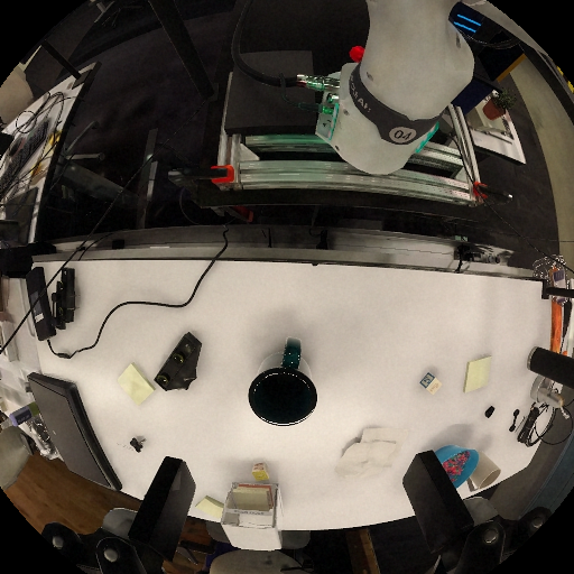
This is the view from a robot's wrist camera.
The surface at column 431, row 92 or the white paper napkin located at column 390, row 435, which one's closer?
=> surface at column 431, row 92
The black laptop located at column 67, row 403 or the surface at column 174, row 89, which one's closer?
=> black laptop located at column 67, row 403
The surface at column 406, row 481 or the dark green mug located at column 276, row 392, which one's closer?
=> surface at column 406, row 481
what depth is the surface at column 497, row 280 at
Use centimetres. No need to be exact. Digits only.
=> 40
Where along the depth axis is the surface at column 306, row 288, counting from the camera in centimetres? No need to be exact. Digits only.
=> 41
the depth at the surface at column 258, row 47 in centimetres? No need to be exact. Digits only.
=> 37
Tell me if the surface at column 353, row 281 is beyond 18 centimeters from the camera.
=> Yes.
